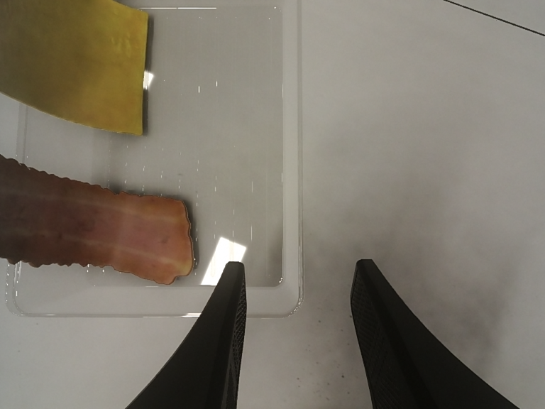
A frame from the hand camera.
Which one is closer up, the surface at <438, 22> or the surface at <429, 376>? The surface at <429, 376>.
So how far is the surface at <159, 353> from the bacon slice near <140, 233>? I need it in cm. About 7.1cm.
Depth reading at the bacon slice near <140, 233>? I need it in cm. About 19.7cm.
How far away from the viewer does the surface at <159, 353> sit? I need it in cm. About 19.7cm.
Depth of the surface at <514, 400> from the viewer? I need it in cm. About 19.1cm.
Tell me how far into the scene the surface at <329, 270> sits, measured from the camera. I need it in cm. About 20.0cm.
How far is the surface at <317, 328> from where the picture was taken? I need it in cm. About 19.7cm.
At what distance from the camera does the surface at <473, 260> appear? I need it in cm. About 19.9cm.
